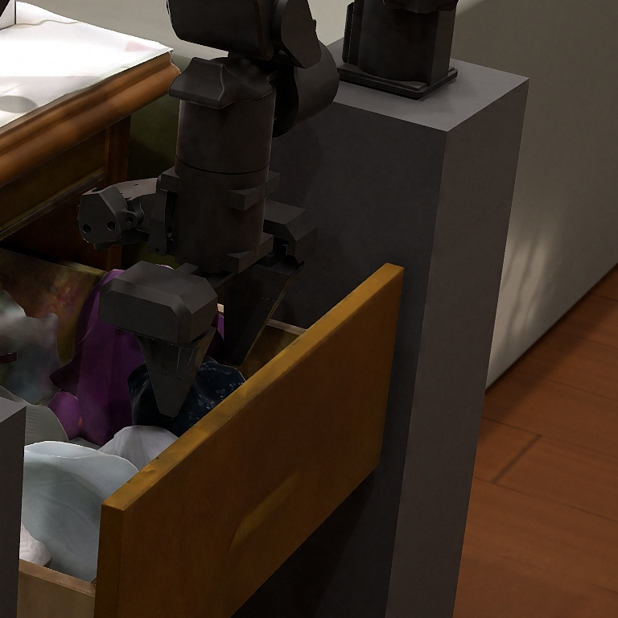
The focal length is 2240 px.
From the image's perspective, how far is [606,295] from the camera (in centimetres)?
244.2

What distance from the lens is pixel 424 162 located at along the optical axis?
1.457 meters

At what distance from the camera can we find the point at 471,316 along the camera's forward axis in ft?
5.197

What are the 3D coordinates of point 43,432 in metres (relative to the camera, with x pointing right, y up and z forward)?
(-0.168, -0.078, 1.413)

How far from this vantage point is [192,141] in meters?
1.330

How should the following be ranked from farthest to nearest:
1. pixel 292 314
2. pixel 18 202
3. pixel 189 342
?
1. pixel 292 314
2. pixel 18 202
3. pixel 189 342

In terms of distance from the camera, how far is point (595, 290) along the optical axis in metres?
2.451

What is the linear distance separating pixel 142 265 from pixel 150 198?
51 millimetres

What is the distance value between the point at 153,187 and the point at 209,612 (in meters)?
0.266

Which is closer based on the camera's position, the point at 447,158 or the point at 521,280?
the point at 447,158

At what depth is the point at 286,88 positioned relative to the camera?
53.94 inches

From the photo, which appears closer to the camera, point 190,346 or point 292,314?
point 190,346

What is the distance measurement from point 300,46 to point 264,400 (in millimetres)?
212

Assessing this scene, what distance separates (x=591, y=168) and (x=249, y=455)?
1.068 metres

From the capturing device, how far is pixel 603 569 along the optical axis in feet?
6.273

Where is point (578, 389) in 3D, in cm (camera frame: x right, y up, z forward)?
(26.9, -8.0, 222.4)

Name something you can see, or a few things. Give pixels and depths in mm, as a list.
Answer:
- white patterned cloth [59, 51]: 1502 mm

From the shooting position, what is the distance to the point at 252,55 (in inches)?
51.50
